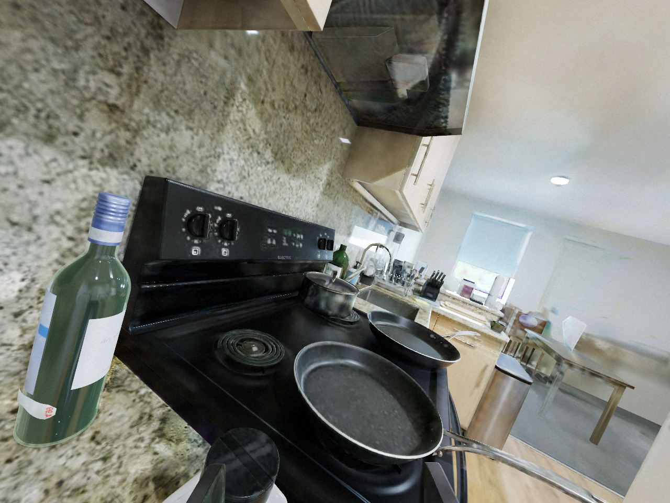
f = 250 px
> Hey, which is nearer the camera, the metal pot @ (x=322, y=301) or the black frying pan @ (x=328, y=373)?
The black frying pan
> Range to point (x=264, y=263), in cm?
75.2 cm
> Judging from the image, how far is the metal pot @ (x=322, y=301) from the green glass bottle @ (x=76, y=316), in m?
0.606 m
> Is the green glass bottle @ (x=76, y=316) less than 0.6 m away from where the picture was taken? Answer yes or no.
Yes
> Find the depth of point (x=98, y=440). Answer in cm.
32.0 cm
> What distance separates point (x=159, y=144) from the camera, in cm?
46.5 cm
